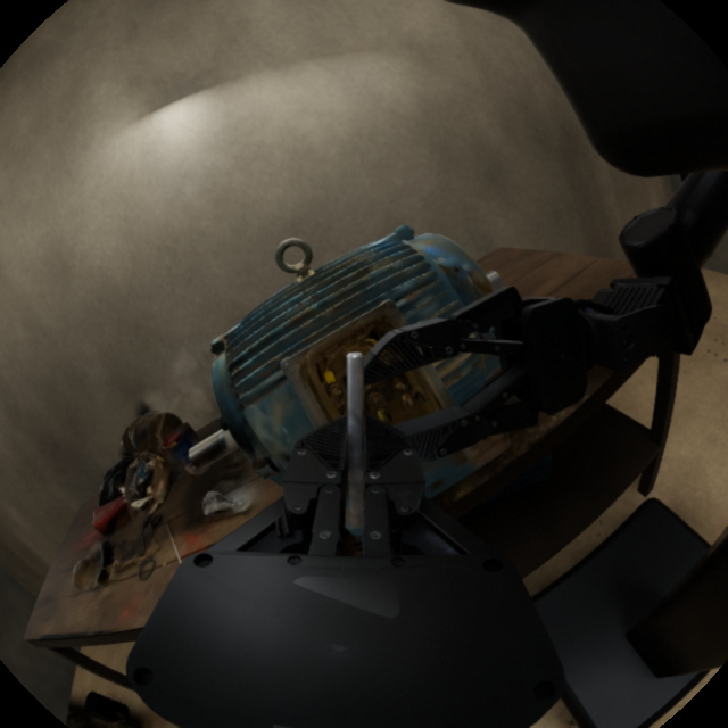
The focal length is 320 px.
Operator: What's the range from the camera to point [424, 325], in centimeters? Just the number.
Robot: 20
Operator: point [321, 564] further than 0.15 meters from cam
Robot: no
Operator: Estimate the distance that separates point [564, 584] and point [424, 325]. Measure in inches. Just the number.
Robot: 36
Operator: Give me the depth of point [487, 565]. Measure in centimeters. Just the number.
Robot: 6
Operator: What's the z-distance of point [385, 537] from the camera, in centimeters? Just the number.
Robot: 9
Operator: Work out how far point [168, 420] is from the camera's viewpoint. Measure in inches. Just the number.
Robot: 34
